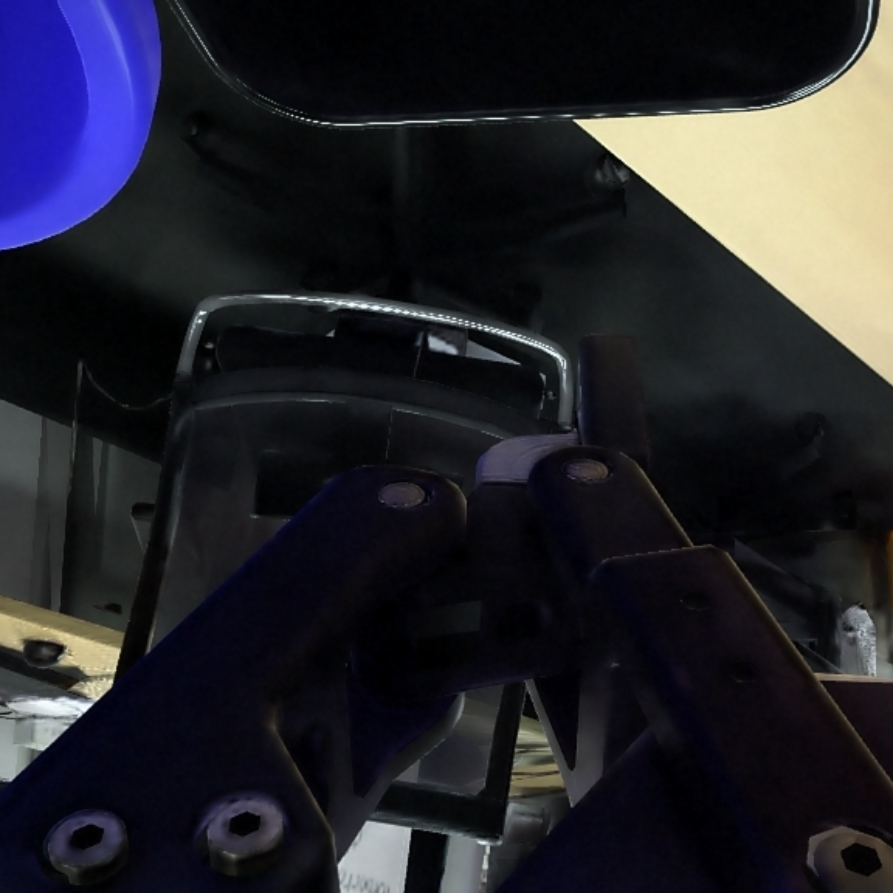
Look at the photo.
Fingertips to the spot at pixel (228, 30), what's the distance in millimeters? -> ~258 mm
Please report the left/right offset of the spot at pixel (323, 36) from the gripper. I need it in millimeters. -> left: 107 mm
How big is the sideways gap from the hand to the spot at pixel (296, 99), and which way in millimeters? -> left: 113 mm
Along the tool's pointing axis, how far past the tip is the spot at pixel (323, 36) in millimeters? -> ~248 mm
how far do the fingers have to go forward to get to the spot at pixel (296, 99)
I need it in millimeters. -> ~228 mm
